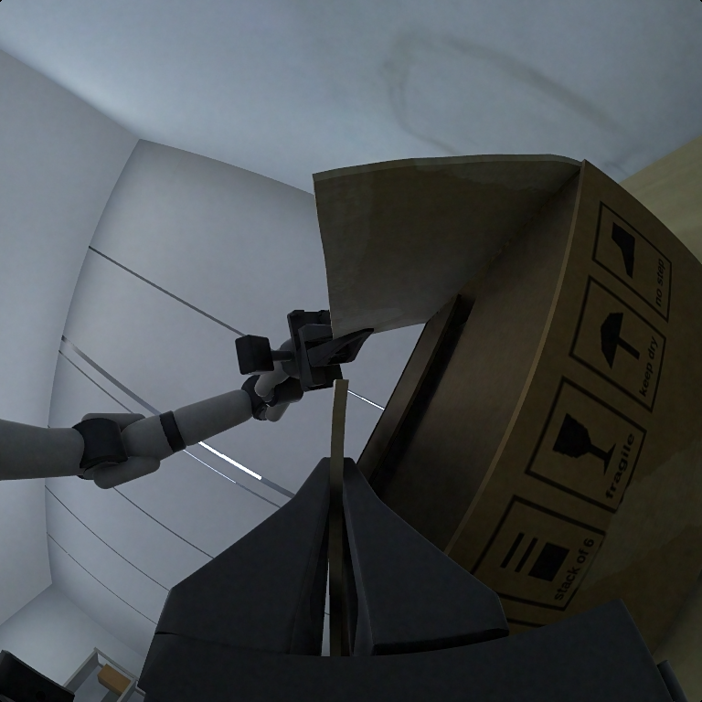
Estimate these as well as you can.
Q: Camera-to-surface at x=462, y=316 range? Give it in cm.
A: 34.0 centimetres
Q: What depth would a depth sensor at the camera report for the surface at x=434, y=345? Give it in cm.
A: 29.2 centimetres
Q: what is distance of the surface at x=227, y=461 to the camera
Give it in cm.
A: 160.2 centimetres
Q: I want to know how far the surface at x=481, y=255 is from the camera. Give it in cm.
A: 20.8 centimetres
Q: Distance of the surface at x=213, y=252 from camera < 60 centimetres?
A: no
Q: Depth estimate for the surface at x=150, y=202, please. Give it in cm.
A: 153.0 centimetres
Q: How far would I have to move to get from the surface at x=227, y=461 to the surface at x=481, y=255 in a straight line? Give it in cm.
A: 168.8 centimetres
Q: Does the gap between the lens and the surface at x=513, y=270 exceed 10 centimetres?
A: yes
